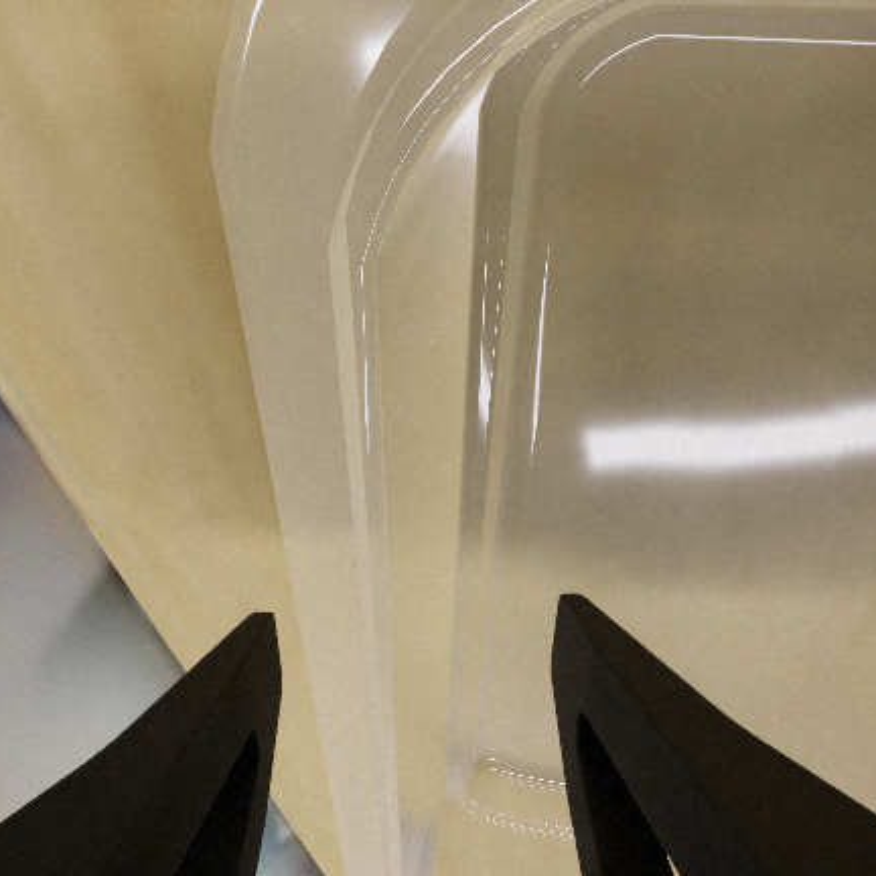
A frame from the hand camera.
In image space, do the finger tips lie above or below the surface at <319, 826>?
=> In the photo, the finger tips are above the surface at <319, 826>.
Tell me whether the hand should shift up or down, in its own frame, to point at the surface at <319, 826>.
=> To aim directly at the surface at <319, 826>, the end effector must shift, in its own frame, down.
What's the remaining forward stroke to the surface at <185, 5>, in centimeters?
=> Around 2.1 centimeters forward.
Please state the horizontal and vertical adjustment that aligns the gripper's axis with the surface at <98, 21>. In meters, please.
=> In the end effector's frame, pointing the fingers straight at the surface at <98, 21> calls for a shift of 0.038 meters left and 0.074 meters up.
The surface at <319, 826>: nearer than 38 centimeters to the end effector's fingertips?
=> yes
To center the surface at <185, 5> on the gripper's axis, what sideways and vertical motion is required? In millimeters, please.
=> The gripper should go 26 millimeters left and 76 millimeters up.
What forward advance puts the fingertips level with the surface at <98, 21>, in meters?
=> Looks like 0.024 meters.
